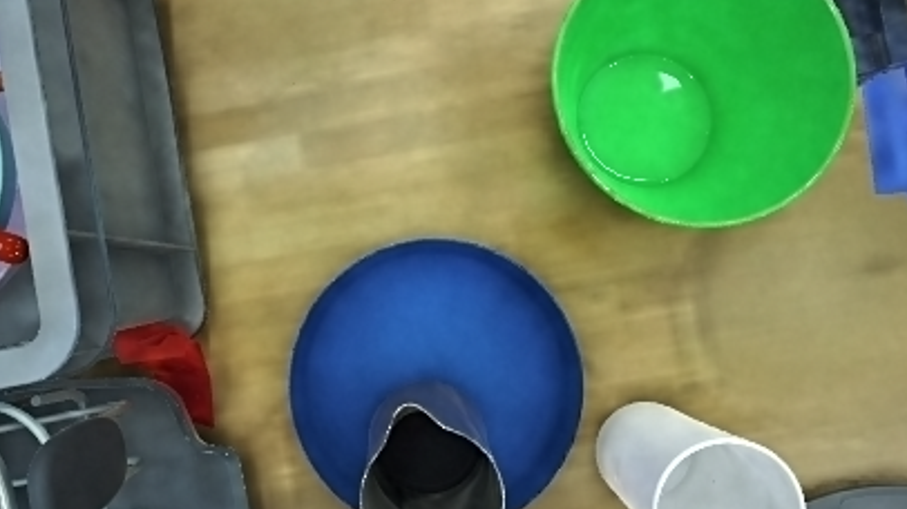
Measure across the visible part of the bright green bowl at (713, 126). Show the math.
Physical size ≈ 15.5 cm
Edges: (551, 79), (855, 79)
Size in pixels = 855 − 551 = 304 px
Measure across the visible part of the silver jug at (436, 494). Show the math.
Physical size ≈ 7.3 cm
Edges: (362, 484), (504, 505)
Size in pixels = √((504 − 362)² + (505 − 484)²) = 144 px
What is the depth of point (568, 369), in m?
0.287
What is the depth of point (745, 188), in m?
0.253
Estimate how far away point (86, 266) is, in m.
0.203
